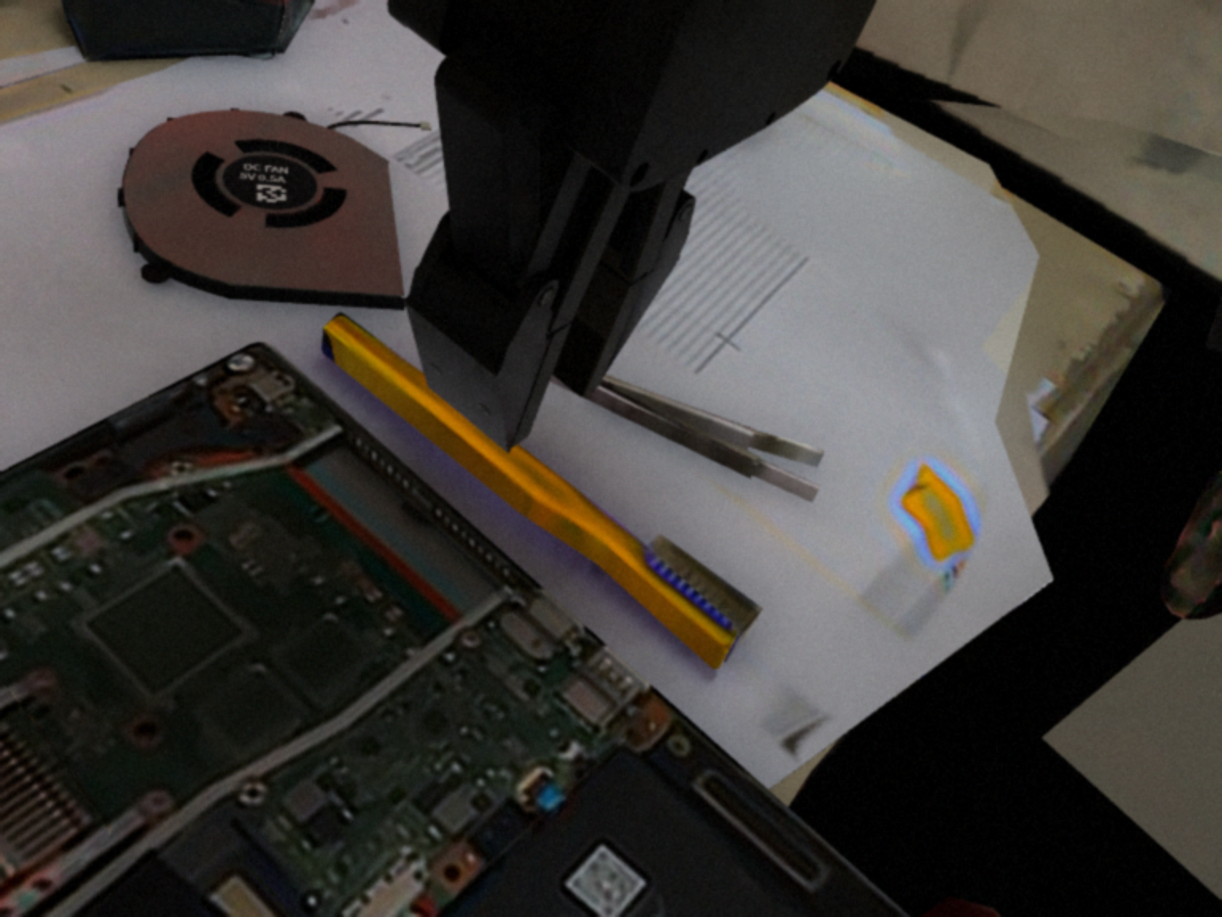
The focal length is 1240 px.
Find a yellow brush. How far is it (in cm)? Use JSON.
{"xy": [694, 597], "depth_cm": 29.6}
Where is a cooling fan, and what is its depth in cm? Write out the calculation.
Pixel: (196, 191)
Edge pixels: (118, 194), (394, 215)
Size in pixels = √((394 − 118)² + (215 − 194)²) = 277 px
Physical size ≈ 8.0 cm
Distance = focal length × physical size / size in pixels = 1240 × 8.0 / 277 = 35.8 cm
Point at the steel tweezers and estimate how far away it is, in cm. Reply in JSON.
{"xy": [735, 456], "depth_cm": 34.5}
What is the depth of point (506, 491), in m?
0.310
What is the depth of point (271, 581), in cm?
26.3
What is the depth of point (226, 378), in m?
0.295
